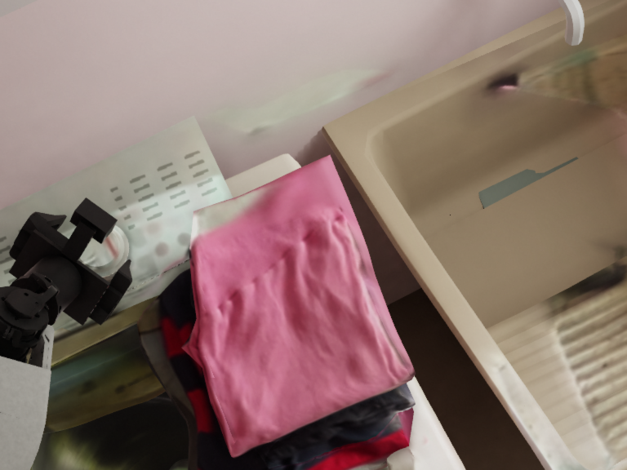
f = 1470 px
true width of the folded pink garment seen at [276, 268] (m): 0.2
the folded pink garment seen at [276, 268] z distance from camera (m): 1.6
